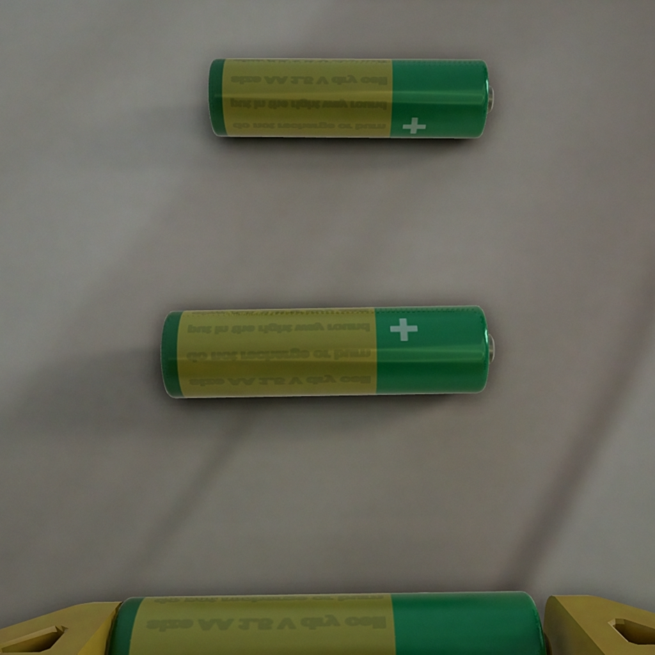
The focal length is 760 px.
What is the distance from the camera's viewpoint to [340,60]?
0.435ft

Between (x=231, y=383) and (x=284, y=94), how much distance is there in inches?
2.05

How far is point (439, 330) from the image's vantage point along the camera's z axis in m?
0.111

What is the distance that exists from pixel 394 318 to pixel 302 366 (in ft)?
0.050

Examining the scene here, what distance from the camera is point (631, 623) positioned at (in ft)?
0.264

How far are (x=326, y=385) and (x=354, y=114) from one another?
4.9 cm

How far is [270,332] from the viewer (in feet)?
0.366

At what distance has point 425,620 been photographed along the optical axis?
85 mm

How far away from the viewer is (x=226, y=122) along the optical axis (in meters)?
0.133

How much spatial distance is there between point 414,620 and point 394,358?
38 millimetres

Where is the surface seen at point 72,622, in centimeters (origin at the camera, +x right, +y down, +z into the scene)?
(-2.8, 3.3, 8.3)

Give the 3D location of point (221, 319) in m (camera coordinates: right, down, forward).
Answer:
(-0.016, -0.001, 0.113)

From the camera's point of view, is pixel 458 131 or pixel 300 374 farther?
pixel 458 131

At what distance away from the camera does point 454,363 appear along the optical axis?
0.111 meters

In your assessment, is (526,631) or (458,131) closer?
(526,631)

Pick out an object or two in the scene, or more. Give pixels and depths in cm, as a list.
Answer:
- battery (423,339): 11.1 cm

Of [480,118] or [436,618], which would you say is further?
[480,118]

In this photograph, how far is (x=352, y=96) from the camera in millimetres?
130
